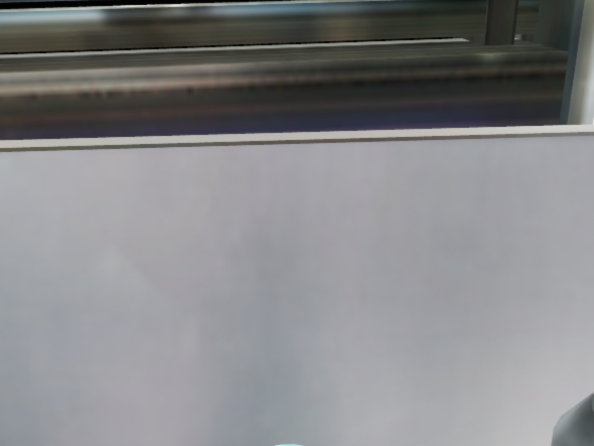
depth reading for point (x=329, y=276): 0.245 metres
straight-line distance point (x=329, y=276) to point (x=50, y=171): 0.104 metres
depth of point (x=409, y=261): 0.245 metres
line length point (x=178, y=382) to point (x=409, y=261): 0.100 metres
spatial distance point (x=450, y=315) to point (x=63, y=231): 0.146 metres
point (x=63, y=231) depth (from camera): 0.229 metres
